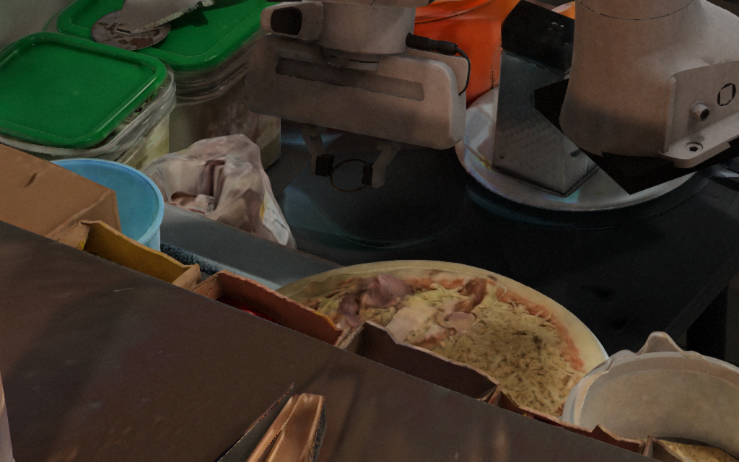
From where the picture was taken, point (238, 201) is about 8.8 ft away.
Of point (138, 250) and point (226, 66), the one in front from the camera's view is point (138, 250).
The estimated depth of point (613, 66) from the camera is 8.4 ft.
